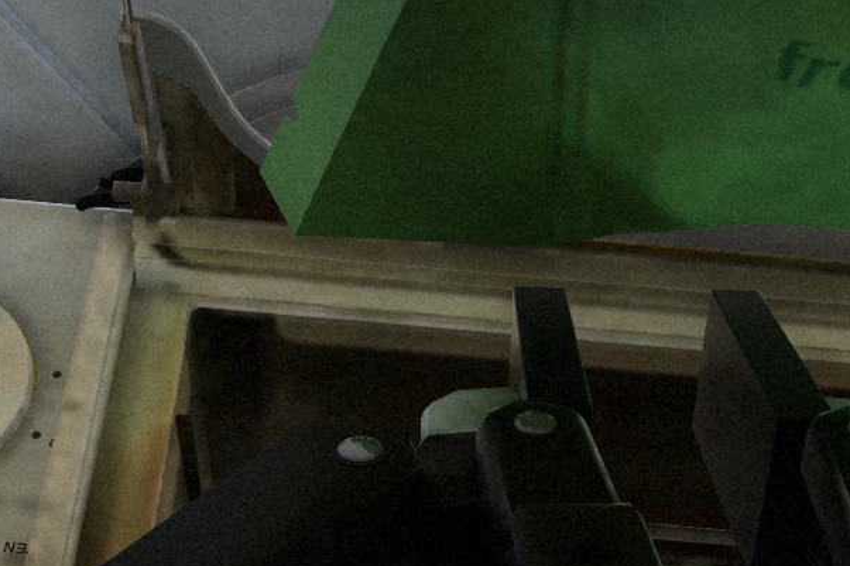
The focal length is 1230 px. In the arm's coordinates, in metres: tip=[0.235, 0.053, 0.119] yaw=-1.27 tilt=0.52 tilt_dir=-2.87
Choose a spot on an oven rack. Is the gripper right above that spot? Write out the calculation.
Oven rack: at (689, 531)
Spot straight below the gripper: (618, 145)
Gap right in the picture: about 0.018 m
Gap up in the picture: about -0.054 m
Picture right, in the arm's axes = (cos(yaw), sin(yaw)) = (cos(-1.27), sin(-1.27)) = (0.296, -0.955)
Picture up, in the arm's axes = (-sin(yaw), cos(yaw)) = (0.955, 0.296)
Move = gap right * picture right + gap up * picture up = 0.018 * (0.296, -0.955) + (-0.054) * (0.955, 0.296) = (-0.046, -0.033) m
New position = tip + move = (0.235, 0.053) + (-0.046, -0.033) = (0.189, 0.020) m
Length of the move = sqrt((-0.046)^2 + (-0.033)^2) = 0.057 m
Lined up (within 0.02 m)? 0.057 >= 0.02, so no
